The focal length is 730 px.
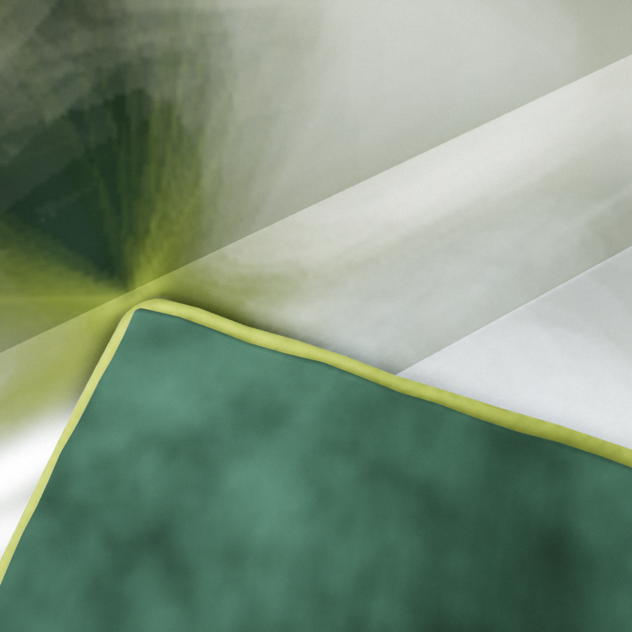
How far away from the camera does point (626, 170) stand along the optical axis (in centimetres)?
16.0

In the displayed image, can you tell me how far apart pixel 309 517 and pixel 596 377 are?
0.230ft

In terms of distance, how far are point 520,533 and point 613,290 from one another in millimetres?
68

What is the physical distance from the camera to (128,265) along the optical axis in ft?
0.38

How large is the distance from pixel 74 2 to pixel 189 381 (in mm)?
58

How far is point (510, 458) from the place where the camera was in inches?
4.30

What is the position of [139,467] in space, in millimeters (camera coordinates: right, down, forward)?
(-26, 23, 109)

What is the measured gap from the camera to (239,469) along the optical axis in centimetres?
10.9

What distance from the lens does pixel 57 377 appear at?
0.415 feet

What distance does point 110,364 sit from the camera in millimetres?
116

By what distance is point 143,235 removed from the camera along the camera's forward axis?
0.11m

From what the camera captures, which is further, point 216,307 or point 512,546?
point 216,307

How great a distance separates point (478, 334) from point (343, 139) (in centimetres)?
5.2

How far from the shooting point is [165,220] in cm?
11.1

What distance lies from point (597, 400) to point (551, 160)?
1.99 inches

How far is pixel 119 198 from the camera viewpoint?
0.10m

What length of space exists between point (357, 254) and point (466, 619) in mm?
69

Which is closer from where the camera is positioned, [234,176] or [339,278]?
[234,176]

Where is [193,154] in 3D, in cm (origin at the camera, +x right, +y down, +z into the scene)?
(-1.7, -2.3, 10.3)

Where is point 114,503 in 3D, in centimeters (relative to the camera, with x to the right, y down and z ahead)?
(-3.0, 2.8, 10.7)

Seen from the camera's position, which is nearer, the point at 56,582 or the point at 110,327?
the point at 56,582
